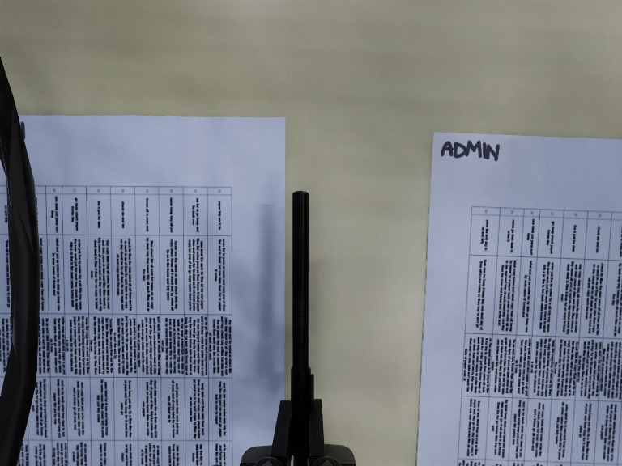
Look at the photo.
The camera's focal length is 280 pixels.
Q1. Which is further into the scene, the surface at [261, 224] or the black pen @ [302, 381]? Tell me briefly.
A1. The surface at [261, 224], it's more distant.

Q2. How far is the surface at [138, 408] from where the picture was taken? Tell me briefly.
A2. That's 19.1 cm.

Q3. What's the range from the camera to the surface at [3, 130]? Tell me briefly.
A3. It's roughly 7.3 cm from the lens.

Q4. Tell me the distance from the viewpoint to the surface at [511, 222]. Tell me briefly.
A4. The camera is 18.8 cm from the surface at [511, 222].

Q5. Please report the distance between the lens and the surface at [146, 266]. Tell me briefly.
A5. It's roughly 18.8 cm from the lens.

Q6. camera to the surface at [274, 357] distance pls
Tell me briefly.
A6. About 19.0 cm.

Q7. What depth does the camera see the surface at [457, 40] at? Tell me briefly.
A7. Its depth is about 18.5 cm.

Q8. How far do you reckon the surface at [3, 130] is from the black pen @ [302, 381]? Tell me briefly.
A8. Estimated: 14.4 cm.

